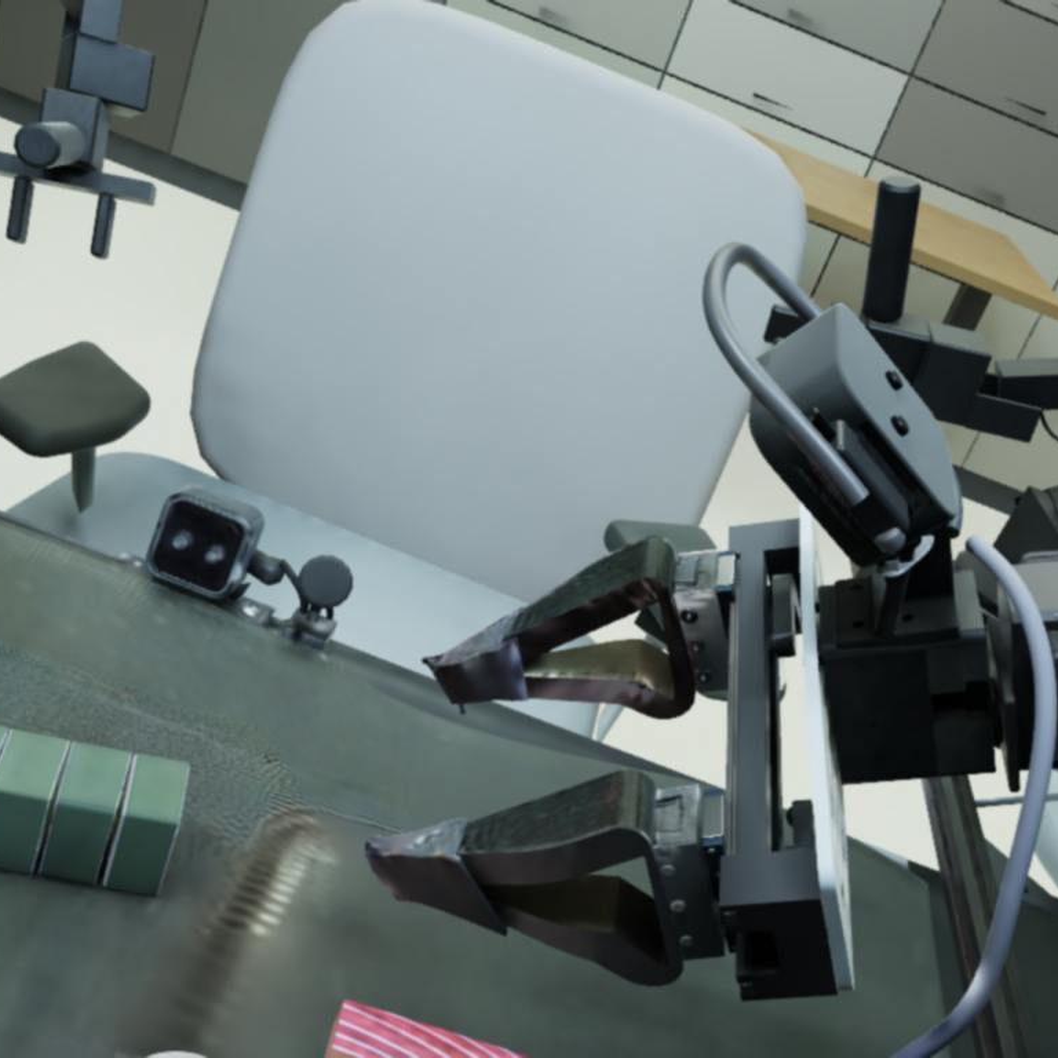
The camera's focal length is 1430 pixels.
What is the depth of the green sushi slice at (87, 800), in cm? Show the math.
Real size ≈ 5.0 cm
Edge pixels: (67, 880), (101, 746)
Size in the image = √((101 - 67)² + (880 - 746)²) = 138 px
Depth = focal length × real size / size in the image = 1430 × 5.0 / 138 = 51.8 cm
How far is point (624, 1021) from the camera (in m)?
0.571
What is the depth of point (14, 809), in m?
0.507
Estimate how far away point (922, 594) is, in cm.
35.3
